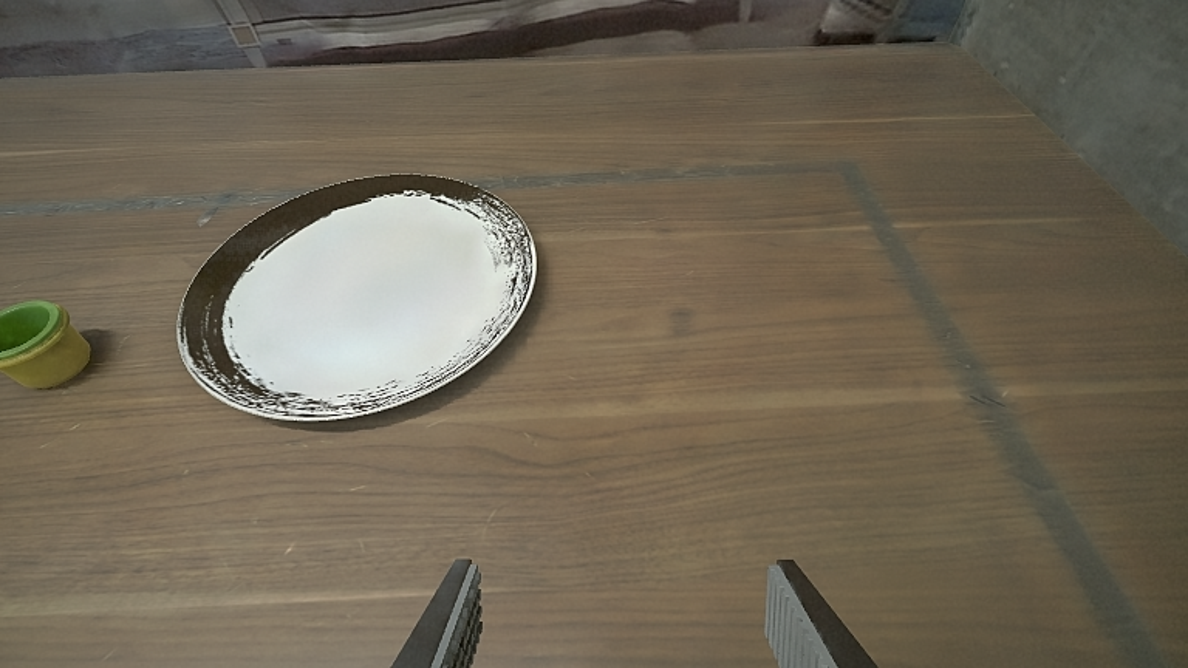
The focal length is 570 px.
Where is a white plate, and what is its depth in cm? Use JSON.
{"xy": [307, 286], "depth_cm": 45.0}
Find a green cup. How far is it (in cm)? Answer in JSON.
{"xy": [40, 316], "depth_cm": 39.5}
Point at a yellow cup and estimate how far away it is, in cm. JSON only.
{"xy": [48, 364], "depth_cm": 38.0}
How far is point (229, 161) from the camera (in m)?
0.573
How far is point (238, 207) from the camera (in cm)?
52.3
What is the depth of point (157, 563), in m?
0.315
